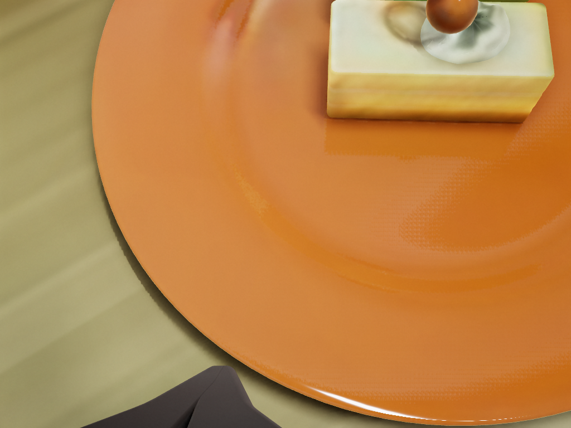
I need the approach-axis distance from the fingertips to the yellow pastry at pixel (494,61). Give it in millimeters. Don't use digits. Answer: eighty-four millimetres
How much more forward travel do the fingers need to be level with the spot at pixel (150,103), in millimeters? Don't use digits. Answer: ninety-nine millimetres
left/right distance from the fingertips to the yellow pastry at pixel (494,61)
Give it in millimeters. Don't use digits. Answer: right: seventy-three millimetres
Does the ray from the fingers go within 31 millimetres of the spot at pixel (426,126)? Answer: no
